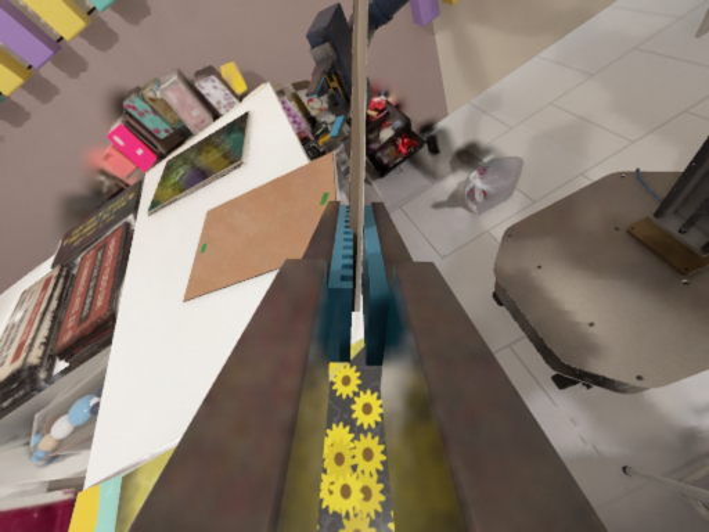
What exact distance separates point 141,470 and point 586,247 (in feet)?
3.453

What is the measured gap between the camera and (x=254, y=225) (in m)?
0.475

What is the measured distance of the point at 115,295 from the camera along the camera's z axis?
573 millimetres

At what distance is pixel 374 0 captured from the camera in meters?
0.538

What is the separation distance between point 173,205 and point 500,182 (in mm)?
1292

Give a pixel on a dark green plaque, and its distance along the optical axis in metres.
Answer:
(190, 171), 0.681 metres

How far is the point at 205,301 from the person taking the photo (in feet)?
1.444

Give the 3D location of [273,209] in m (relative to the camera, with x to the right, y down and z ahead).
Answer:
(-0.137, -0.095, 0.472)

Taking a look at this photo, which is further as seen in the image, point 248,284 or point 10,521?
point 10,521

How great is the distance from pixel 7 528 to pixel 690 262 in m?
2.387

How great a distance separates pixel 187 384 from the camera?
1.227 feet

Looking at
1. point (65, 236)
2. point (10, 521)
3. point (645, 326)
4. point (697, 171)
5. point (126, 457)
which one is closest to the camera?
point (126, 457)

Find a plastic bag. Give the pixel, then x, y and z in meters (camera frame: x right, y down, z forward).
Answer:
(493, 184), at (0.645, -0.375, 1.294)

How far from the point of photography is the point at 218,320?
16.03 inches

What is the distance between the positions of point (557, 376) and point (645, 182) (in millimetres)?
642

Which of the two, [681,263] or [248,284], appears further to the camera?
[681,263]

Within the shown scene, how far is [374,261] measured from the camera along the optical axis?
5.2 cm

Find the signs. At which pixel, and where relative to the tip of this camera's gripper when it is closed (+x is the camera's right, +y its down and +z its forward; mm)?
[58, 294], offset (-721, 81, 593)

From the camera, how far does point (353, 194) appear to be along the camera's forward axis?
65mm

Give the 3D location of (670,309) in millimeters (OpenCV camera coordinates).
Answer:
(757, 104, 668)
